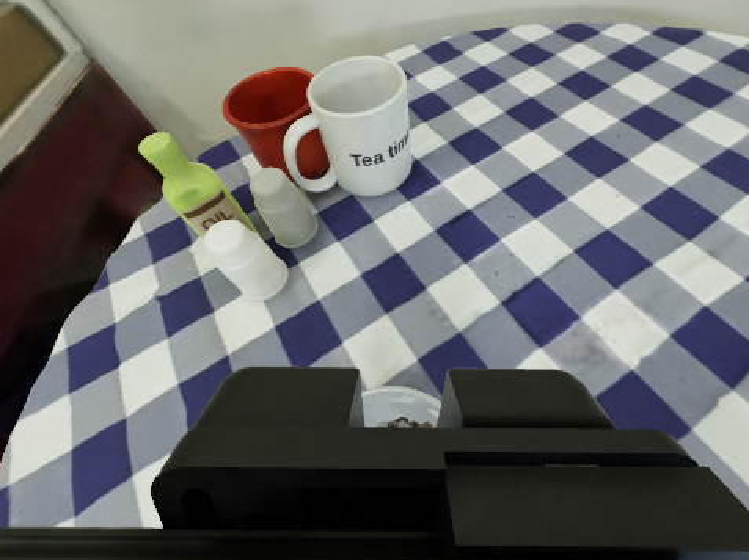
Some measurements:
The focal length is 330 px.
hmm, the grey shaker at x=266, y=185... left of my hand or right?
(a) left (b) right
(a) left
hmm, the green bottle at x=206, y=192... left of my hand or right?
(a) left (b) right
(a) left
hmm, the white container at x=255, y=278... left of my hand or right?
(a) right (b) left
(b) left
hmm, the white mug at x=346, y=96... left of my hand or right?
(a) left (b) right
(a) left
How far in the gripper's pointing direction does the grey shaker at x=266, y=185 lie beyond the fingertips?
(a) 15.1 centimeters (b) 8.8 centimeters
(a) 15.1 centimeters
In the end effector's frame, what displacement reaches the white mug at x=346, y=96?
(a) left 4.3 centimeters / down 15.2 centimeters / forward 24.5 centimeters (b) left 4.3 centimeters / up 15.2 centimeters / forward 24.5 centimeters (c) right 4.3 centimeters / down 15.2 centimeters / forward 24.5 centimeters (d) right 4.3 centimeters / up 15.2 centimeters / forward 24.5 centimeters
(b) left 4.3 centimeters / up 15.2 centimeters / forward 24.5 centimeters
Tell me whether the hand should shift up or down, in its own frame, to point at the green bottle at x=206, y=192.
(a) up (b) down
(a) up
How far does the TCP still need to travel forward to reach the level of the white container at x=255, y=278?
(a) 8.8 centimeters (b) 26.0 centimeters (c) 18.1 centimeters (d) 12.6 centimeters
(d) 12.6 centimeters
